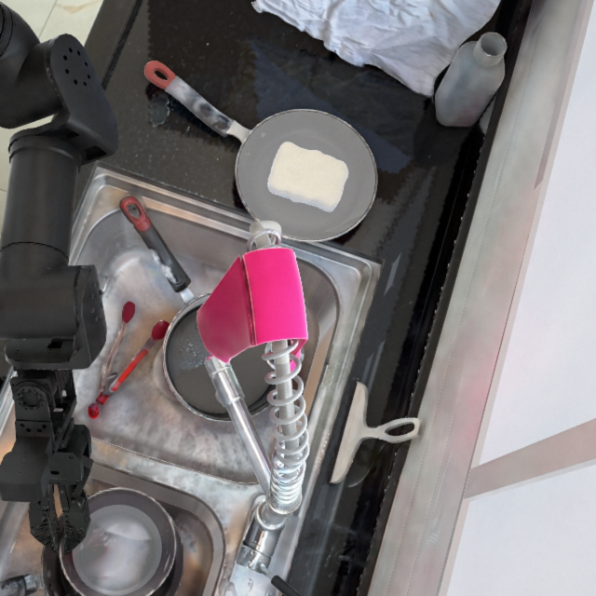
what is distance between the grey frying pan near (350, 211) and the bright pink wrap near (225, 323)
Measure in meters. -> 0.63
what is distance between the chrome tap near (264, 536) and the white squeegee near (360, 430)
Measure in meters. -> 0.18
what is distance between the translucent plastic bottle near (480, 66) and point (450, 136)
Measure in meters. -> 0.16
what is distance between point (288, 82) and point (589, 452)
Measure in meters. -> 0.96
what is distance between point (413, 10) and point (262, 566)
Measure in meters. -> 0.76
